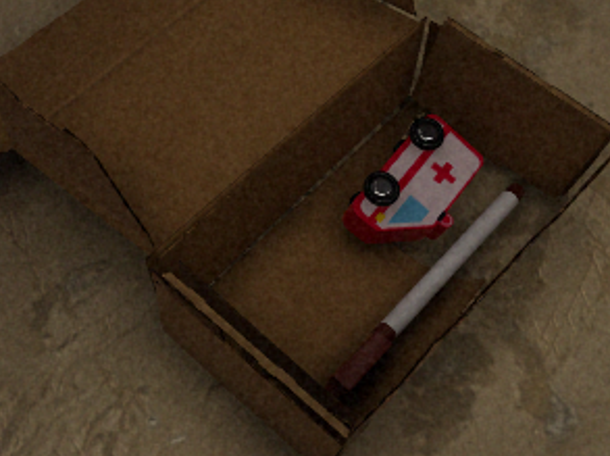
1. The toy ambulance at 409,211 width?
0.041 m.
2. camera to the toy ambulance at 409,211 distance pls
0.342 m.
